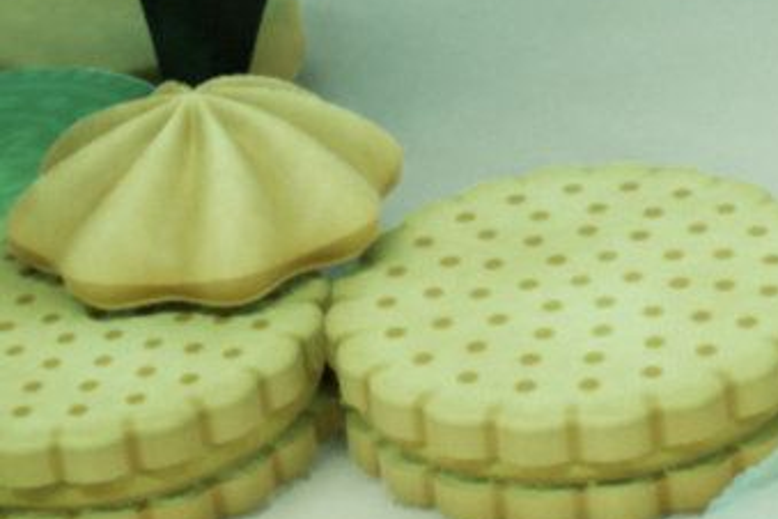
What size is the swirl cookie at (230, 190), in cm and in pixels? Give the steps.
Actual span ~ 3.4 cm
Endpoints: (18, 198), (396, 184)
Apparent span = sqrt((396 - 18)**2 + (198 - 184)**2) = 378 px
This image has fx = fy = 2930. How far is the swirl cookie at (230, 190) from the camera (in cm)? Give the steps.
Distance = focal length * actual span / apparent span = 2930 * 3.4 / 378 = 26.4 cm
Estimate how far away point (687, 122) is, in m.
0.312
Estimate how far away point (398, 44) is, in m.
0.335
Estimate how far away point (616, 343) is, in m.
0.251
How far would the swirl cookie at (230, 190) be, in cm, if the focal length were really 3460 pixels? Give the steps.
Distance = focal length * actual span / apparent span = 3460 * 3.4 / 378 = 31.1 cm
